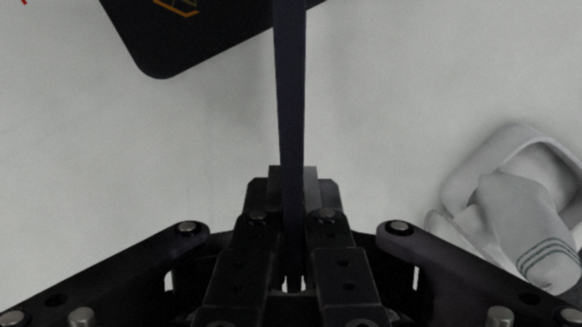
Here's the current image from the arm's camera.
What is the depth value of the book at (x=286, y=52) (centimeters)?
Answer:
14.3 cm
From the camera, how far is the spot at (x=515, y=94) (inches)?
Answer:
16.2 in
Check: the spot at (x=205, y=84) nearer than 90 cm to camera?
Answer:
yep
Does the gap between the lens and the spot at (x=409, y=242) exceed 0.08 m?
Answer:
yep
